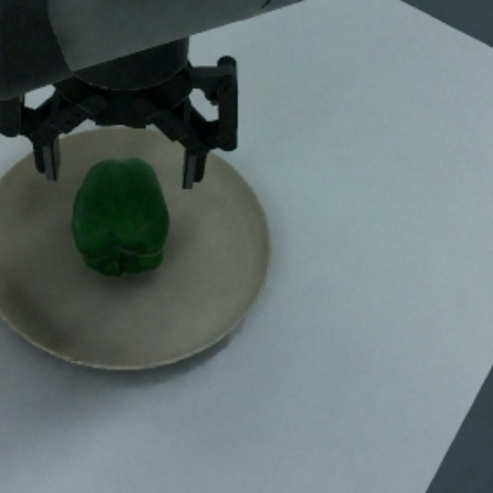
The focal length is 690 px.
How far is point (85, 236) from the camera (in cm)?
48.2
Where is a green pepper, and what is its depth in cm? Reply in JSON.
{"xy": [110, 238], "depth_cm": 48.5}
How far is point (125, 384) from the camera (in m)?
0.484
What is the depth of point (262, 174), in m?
0.620
